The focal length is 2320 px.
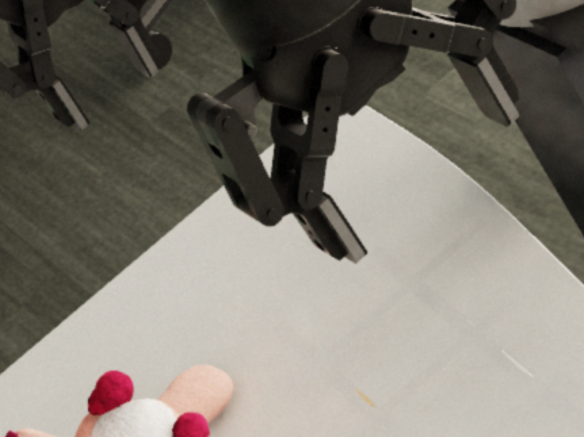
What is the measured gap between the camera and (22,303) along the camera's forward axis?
10.689ft

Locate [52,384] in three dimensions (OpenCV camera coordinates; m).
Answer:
(-0.188, 0.131, 1.821)

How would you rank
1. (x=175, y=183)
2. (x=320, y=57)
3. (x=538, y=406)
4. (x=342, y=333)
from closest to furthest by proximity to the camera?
(x=320, y=57) < (x=538, y=406) < (x=342, y=333) < (x=175, y=183)

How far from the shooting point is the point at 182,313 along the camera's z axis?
70.98 inches

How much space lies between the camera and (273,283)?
1772 millimetres

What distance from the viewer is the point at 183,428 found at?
1590 millimetres

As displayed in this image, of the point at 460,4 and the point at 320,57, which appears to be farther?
the point at 460,4

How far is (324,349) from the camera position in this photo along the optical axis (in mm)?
1682

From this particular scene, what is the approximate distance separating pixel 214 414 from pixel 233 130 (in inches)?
29.96

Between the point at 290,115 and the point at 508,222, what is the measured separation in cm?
71.9

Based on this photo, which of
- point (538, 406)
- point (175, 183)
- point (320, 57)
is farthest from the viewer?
point (175, 183)

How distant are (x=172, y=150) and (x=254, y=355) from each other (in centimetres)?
165.0

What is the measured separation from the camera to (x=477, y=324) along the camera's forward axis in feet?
5.30

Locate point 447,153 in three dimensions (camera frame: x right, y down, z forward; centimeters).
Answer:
(20.3, -8.5, 301.1)

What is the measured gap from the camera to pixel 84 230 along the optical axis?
3.31m

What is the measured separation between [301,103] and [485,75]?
91mm

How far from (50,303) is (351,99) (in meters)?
2.29

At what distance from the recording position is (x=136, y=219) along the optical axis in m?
3.27

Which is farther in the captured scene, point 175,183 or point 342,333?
point 175,183

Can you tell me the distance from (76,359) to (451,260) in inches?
13.04

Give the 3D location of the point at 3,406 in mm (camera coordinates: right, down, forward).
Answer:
(-227, 148, 1833)

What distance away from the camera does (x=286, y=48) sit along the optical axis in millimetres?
943
